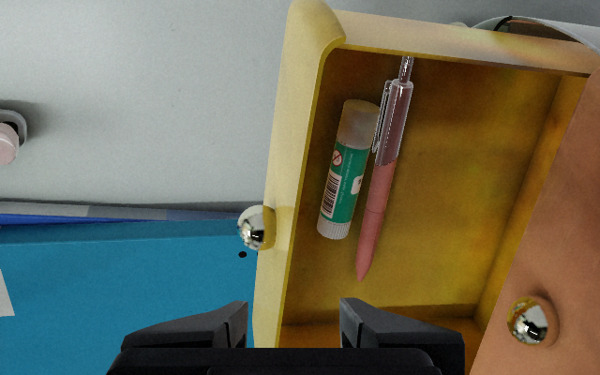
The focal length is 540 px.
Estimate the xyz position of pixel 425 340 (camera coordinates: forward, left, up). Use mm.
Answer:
(124, -29, -35)

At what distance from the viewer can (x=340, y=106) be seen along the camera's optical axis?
11.71 inches

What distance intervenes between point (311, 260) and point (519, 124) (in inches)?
5.96

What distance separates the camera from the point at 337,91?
293mm

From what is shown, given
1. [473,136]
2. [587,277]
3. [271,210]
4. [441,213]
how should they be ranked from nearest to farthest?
1. [587,277]
2. [271,210]
3. [473,136]
4. [441,213]

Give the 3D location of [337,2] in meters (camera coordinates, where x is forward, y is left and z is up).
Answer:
(0.366, -0.025, 0.125)

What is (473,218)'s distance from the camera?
352mm

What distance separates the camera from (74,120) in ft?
1.233

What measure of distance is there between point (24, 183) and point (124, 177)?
69mm

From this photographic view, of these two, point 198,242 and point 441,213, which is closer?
point 441,213

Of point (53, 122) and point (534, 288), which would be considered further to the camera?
point (53, 122)

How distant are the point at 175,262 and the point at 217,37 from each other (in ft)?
0.546

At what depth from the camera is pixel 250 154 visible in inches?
16.20

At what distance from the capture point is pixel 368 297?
0.371 m

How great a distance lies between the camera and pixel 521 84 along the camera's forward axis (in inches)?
12.19

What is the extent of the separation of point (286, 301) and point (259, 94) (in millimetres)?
147

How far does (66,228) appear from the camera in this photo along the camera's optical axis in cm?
39.1

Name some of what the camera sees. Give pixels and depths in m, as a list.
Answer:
- blue folder (88, 214): 0.399 m
- glue stick (334, 226): 0.314 m
